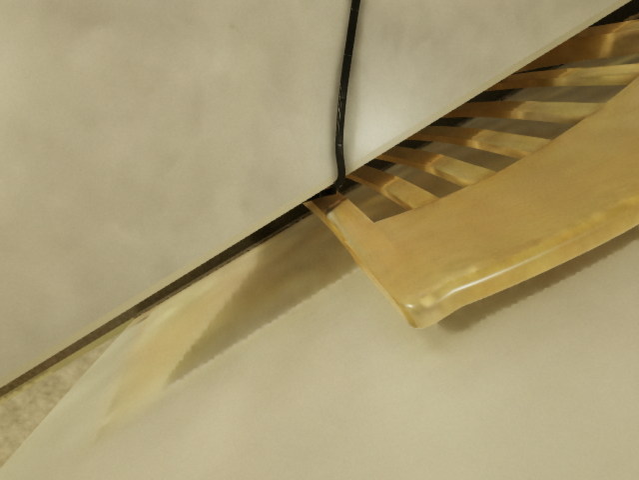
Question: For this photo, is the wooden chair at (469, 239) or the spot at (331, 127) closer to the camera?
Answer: The wooden chair at (469, 239).

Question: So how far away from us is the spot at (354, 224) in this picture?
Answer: About 275 mm.

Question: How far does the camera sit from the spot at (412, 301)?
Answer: About 188 mm.

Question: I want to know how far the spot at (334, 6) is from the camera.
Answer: About 268 mm.

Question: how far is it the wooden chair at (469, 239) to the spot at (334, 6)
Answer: About 226 mm.

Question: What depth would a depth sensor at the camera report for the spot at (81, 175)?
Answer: About 255 mm.

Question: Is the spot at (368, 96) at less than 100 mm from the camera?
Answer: No.

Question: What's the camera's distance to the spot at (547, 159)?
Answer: About 265 mm.

